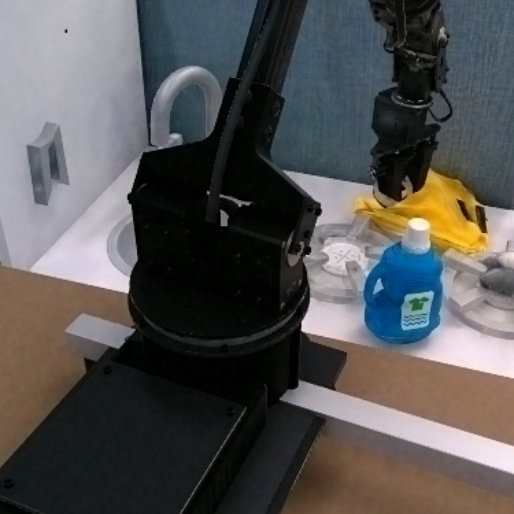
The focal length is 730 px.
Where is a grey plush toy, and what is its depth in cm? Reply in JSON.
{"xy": [513, 270], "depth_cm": 72.2}
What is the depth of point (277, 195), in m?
0.372
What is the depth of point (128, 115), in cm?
89.9
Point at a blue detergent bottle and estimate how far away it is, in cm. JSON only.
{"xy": [414, 313], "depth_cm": 66.2}
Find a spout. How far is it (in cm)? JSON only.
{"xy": [202, 76], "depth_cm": 78.7}
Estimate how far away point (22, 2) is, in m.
0.655
